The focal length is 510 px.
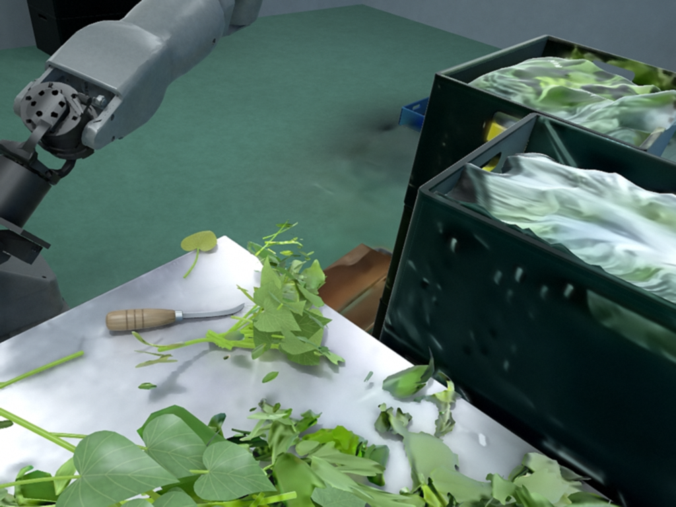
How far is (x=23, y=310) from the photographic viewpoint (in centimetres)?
131.3

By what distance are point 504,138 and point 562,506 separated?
50.0 cm

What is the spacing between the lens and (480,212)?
587 mm

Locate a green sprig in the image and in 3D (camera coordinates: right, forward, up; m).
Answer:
[169, 443], at (-0.139, 0.423, -0.157)

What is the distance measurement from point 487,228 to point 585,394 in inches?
8.70

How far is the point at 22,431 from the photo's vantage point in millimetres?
561

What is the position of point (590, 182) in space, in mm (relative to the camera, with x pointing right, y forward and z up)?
(359, 727, 101)

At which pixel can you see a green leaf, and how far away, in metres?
(414, 374), 0.687 metres

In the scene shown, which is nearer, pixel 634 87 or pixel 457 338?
pixel 457 338

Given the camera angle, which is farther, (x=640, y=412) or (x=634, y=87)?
(x=634, y=87)

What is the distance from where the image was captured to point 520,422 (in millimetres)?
660

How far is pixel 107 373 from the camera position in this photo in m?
0.634

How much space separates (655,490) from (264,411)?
0.452 m

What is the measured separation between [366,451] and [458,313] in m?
0.202

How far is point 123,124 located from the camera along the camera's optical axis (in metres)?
0.587

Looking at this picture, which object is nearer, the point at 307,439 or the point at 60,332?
the point at 307,439

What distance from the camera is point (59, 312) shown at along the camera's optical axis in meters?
1.397

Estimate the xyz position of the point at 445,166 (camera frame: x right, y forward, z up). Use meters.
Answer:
(0.220, 1.041, 0.177)

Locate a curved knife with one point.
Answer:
(159, 319)

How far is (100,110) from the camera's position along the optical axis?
63.1 cm
